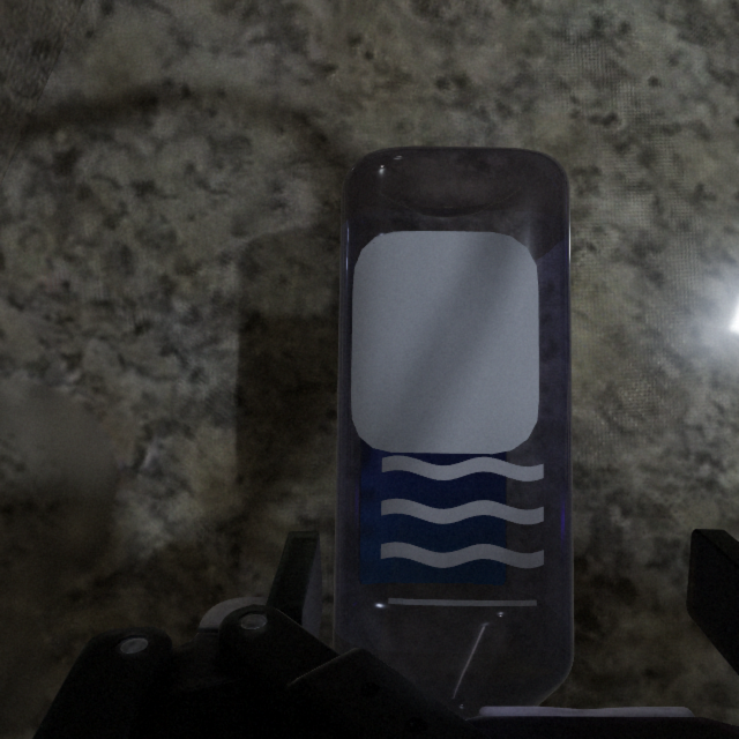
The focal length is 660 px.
the water bottle at (420,549) camera range (centimetres): 15.2
the point at (234,723) camera range (centimetres): 10.4
the point at (611,502) camera range (centimetres): 21.5
the point at (590,58) camera range (centimetres): 22.7
the point at (143,303) camera range (centimetres): 21.9
the point at (682,453) camera range (centimetres): 21.6
distance from camera to the point at (681,328) (centimetres): 21.9
